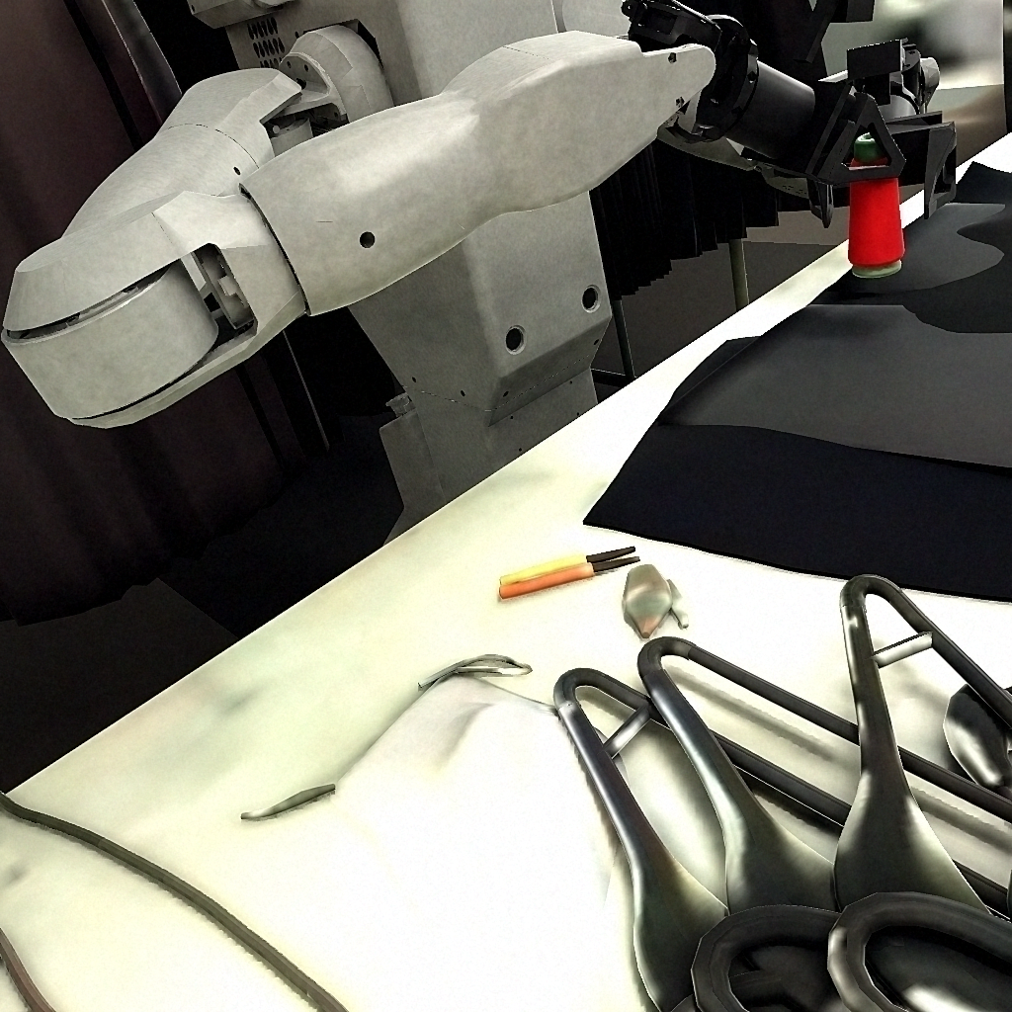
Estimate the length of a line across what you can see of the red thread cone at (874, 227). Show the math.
Actual size ~ 4.2 cm
Endpoints: (849, 227), (902, 227)
Size in the image = 902 - 849 = 53 px
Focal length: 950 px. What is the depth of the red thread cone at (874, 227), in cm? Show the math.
Distance from the camera = focal length * actual size / size in the image = 950 * 4.2 / 53 = 75.3 cm
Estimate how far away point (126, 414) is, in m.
0.581
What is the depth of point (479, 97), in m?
0.617
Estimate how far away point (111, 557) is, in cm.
160.8
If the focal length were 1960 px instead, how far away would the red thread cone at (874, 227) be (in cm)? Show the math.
Distance from the camera = focal length * actual size / size in the image = 1960 * 4.2 / 53 = 155.3 cm
